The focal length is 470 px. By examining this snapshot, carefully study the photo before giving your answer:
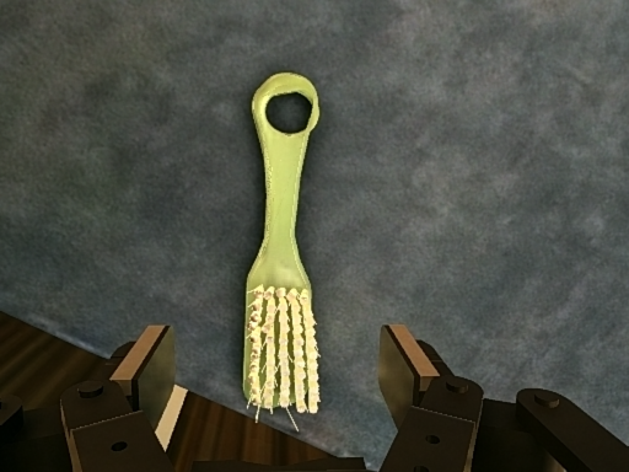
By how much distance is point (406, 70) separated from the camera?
0.709 ft

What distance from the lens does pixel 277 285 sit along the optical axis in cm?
22.4

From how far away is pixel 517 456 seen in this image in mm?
103

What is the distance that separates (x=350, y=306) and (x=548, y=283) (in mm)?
102

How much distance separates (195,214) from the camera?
22.2cm

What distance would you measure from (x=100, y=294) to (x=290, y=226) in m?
0.10

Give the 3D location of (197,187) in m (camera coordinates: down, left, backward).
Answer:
(-0.023, 0.055, -0.220)

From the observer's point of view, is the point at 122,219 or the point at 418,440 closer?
the point at 418,440

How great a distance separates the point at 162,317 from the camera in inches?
9.09

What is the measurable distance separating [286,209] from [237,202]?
2.4cm

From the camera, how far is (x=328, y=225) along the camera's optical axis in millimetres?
228

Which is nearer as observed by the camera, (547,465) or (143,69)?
(547,465)

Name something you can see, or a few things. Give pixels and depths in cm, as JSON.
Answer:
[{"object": "green brush", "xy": [289, 312], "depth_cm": 22.8}]

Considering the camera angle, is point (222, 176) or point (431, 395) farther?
point (222, 176)

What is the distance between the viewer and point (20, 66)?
0.20m

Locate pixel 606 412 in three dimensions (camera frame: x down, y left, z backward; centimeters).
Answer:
(9.7, -16.0, -26.0)

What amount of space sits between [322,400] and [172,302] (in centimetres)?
9.2

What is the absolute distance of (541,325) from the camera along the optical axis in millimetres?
246
